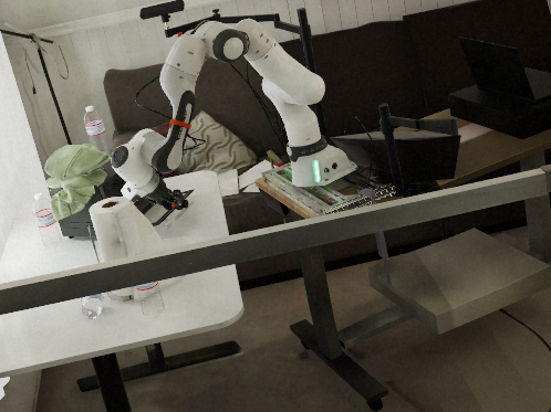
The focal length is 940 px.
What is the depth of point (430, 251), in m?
3.762
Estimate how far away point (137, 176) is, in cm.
289.8
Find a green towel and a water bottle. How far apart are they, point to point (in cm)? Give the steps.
Green towel: at (78, 168), depth ≈ 318.3 cm
Water bottle: at (148, 298), depth ≈ 263.4 cm
Difference across the image ≈ 47.4 cm
Depth difference = 318.3 − 263.4 = 54.9 cm
Straight-line distance = √(difference across the image² + depth difference²) = √(47.4² + 54.9²) = 72.5 cm
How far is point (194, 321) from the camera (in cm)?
260.5
